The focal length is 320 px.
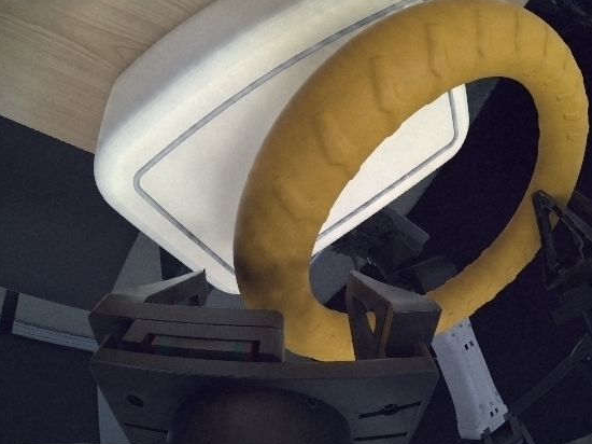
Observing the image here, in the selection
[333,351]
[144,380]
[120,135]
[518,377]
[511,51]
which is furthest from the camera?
[518,377]

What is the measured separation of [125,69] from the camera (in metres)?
0.23

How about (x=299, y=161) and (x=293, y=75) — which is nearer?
(x=299, y=161)

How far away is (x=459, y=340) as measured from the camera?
0.36 m

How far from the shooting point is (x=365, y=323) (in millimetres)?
155

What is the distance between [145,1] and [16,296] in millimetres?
699

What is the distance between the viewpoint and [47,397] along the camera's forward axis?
416 millimetres

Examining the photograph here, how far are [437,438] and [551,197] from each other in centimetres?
132.0

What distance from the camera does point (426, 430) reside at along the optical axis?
110.6cm

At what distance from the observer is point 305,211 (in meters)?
0.12

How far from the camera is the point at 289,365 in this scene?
78mm

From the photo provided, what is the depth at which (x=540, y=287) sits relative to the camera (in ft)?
3.13

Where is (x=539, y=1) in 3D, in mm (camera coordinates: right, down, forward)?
(989, -899, 837)

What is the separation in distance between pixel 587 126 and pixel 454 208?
4.018 feet

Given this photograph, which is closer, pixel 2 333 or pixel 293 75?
pixel 293 75

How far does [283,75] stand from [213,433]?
0.15 m

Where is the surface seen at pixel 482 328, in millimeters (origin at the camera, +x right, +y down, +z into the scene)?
(745, 415, 1096)

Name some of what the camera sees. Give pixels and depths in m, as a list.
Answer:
- yellow ring [282, 190]: 0.119 m
